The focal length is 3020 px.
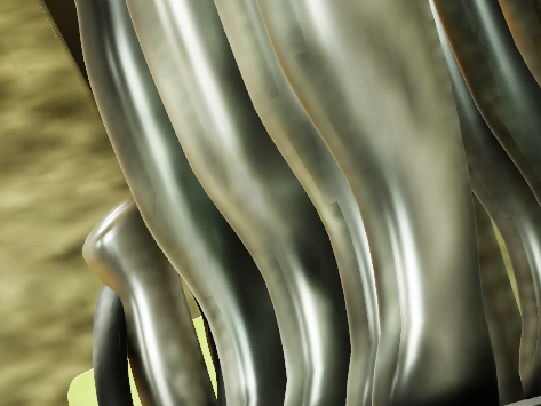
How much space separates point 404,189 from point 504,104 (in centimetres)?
6.8

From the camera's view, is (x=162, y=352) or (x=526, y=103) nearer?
(x=526, y=103)

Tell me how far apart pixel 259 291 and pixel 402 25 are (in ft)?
0.29

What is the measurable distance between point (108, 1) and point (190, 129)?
0.120 feet

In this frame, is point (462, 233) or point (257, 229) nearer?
point (462, 233)

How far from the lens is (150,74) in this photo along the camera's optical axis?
510mm

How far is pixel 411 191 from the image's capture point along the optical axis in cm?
43.3

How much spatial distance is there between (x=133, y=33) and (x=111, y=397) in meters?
0.07

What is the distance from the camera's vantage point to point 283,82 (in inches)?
18.19

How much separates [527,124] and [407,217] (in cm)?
6.9

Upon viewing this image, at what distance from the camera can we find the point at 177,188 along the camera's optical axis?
20.06 inches

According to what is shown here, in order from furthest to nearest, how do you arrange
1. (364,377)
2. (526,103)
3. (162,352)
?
1. (162,352)
2. (526,103)
3. (364,377)

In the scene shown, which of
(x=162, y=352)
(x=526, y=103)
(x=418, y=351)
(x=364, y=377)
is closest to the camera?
(x=418, y=351)

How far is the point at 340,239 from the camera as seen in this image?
46.4 centimetres

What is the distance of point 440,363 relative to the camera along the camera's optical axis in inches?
16.97

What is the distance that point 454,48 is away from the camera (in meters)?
0.50

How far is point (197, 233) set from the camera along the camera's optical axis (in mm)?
510

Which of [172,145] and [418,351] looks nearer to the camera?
[418,351]

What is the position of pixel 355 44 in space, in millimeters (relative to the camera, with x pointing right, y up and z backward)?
(12, 23, -432)

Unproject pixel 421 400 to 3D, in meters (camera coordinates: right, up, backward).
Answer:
(0.022, -0.028, -0.431)

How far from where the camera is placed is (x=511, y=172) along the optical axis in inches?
20.56

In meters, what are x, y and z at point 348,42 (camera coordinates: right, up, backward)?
(0.011, 0.023, -0.432)
